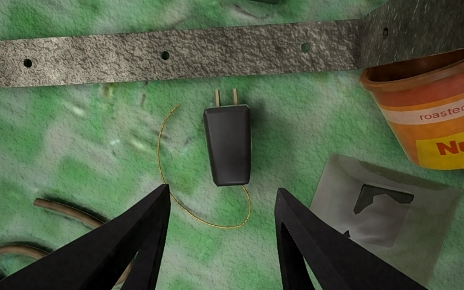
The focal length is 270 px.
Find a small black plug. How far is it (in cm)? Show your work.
Location: (235, 150)
Endpoints: (226, 105), (231, 186)
Size in pixels = √((231 − 226)² + (186 − 105)²) = 81 px
Actual size ≈ 4.3 cm
Depth = focal length × actual size ÷ size in pixels = 270 × 4.3 ÷ 81 = 14.3 cm
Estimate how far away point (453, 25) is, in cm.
8.3
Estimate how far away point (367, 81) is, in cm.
13.0
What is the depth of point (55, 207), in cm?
16.9
